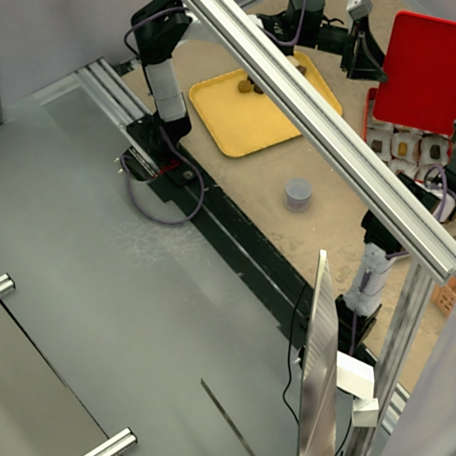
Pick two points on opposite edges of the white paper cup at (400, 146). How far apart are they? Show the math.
Physical size ≈ 6.5 cm
Edges: (391, 145), (418, 150)
Size in pixels = √((418 − 391)² + (150 − 145)²) = 27 px
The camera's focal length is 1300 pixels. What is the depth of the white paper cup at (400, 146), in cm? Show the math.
Depth = focal length × physical size / size in pixels = 1300 × 6.5 / 27 = 313.0 cm
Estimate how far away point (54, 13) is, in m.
2.750
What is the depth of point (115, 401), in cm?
254.4
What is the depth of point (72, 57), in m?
2.903
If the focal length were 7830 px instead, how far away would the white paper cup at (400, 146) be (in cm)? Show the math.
Depth = focal length × physical size / size in pixels = 7830 × 6.5 / 27 = 1885.0 cm
